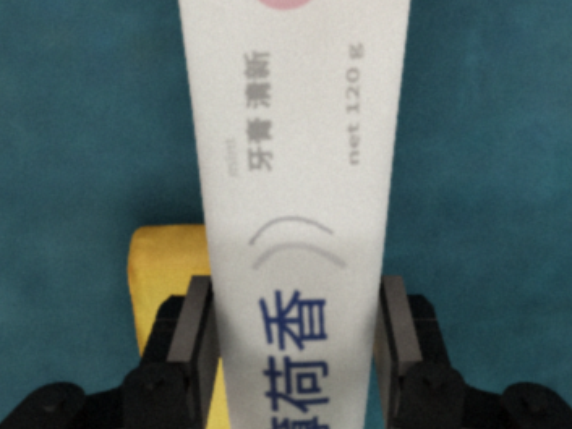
camera depth of the surface at x=135, y=230 - 27.7 cm
nearer to lens (the white toothpaste tube at x=279, y=73 / the surface at x=10, y=15) - The white toothpaste tube at x=279, y=73
the surface at x=519, y=217 depth from viewpoint - 27.0 cm
the surface at x=138, y=387 depth - 14.0 cm
the surface at x=443, y=423 depth - 13.0 cm
the surface at x=362, y=164 range from camera - 15.4 cm
the surface at x=399, y=131 depth from viewpoint - 25.5 cm
